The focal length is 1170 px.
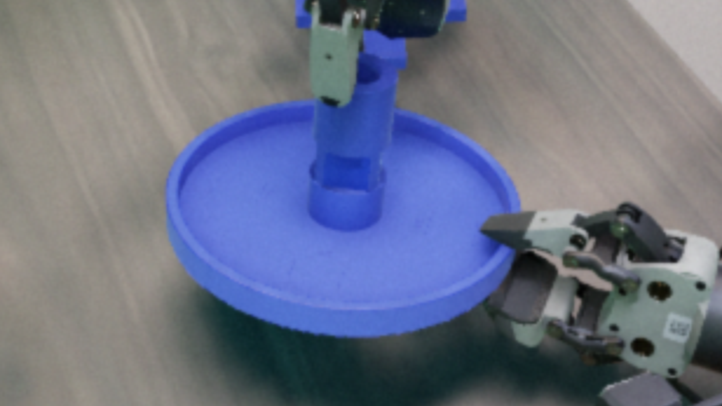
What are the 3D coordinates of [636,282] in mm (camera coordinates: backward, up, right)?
(-596, -41, 141)

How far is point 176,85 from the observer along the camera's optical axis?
2.915 feet

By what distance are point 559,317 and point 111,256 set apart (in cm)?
31.5

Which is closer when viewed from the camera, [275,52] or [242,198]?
[242,198]

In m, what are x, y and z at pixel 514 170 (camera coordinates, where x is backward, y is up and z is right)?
(-0.831, 0.024, 0.110)

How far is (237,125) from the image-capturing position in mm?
715

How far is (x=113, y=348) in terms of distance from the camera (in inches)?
29.08

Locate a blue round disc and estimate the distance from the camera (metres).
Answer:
(385, 282), 0.620 metres

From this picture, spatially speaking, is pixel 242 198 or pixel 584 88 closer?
pixel 242 198

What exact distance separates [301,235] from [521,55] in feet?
1.092

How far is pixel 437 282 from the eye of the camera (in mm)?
624

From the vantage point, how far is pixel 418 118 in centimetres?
73.4

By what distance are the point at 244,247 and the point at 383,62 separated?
12.5cm

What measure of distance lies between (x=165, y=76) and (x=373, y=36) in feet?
0.539

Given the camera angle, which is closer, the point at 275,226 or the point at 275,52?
the point at 275,226

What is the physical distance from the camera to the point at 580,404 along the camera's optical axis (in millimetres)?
709

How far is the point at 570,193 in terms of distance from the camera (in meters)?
0.816

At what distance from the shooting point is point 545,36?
36.25 inches
